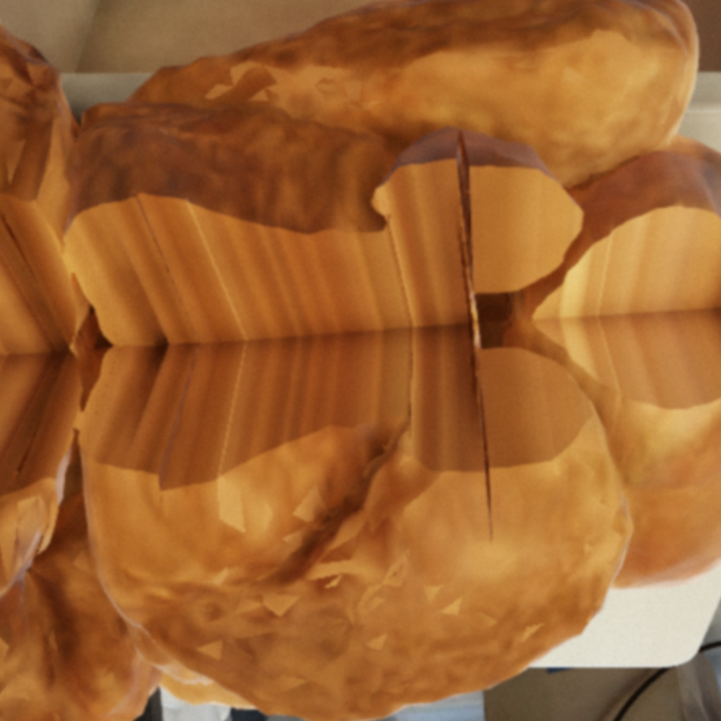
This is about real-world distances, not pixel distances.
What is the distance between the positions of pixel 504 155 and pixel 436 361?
0.082 ft

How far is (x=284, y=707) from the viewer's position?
0.386ft

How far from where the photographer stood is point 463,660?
0.113 m

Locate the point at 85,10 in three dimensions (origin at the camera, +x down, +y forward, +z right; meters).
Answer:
(-0.061, 0.191, -0.048)

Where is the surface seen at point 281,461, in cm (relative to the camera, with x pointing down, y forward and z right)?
(1.1, 11.2, -0.8)

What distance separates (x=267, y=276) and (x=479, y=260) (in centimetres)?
2.3

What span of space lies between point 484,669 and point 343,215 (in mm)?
51

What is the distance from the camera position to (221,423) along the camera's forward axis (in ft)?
0.381

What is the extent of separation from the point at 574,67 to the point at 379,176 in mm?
23

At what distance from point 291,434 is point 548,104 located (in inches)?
1.68

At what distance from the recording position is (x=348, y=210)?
113mm

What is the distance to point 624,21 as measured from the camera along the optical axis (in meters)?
0.108

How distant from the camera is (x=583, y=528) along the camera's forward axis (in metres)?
0.110

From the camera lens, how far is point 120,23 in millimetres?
195

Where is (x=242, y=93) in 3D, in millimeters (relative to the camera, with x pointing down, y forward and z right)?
(-30, 124, -13)

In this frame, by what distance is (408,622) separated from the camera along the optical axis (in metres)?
0.111

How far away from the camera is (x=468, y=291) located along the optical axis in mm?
121

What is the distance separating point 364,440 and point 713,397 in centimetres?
3.7
